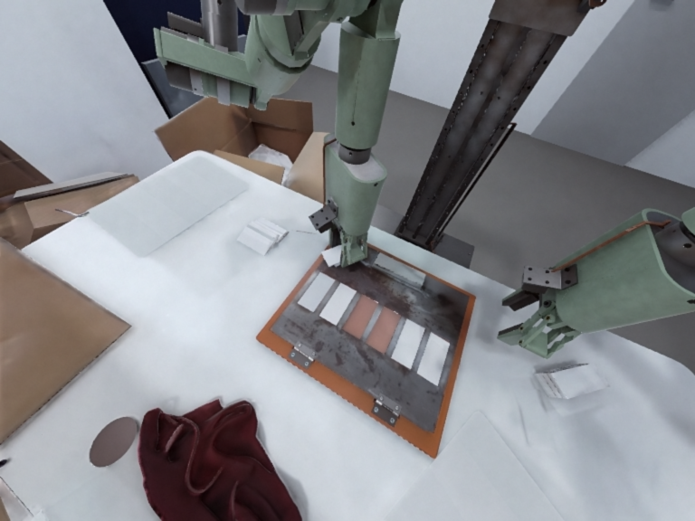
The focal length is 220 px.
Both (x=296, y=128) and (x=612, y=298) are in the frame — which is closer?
(x=612, y=298)

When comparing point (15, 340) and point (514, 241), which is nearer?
point (15, 340)

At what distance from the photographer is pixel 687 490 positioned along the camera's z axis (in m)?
0.306

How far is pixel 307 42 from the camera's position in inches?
7.24

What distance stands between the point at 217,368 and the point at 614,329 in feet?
6.405

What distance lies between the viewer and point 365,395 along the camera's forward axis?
0.326 meters

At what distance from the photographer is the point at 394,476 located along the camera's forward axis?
291 mm

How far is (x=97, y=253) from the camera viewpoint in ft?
1.390

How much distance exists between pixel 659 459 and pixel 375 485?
0.425 meters

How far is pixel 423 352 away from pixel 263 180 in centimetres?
54.7

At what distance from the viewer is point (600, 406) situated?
35.6cm

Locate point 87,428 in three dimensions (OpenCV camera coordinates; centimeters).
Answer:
(-34.4, 22.2, 29.0)

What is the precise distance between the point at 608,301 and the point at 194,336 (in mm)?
523

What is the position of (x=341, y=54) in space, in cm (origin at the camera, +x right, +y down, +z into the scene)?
(-0.5, -16.1, 17.2)

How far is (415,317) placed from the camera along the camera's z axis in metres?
0.395

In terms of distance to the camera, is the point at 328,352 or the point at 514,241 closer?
the point at 328,352

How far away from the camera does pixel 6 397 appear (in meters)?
0.295
